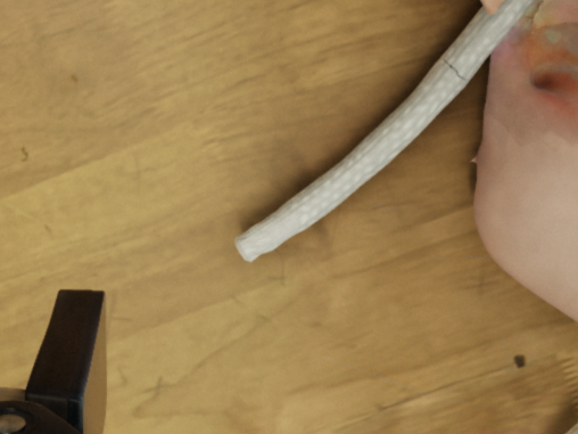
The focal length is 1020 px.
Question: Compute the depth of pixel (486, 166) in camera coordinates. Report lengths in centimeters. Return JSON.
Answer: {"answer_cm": 38.7}

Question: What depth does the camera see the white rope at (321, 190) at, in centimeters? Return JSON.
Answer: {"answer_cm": 39.4}

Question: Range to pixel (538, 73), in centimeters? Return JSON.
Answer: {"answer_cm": 38.8}

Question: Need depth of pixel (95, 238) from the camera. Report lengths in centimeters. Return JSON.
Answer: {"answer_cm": 41.4}

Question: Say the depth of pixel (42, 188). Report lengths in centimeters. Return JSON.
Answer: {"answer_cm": 40.6}

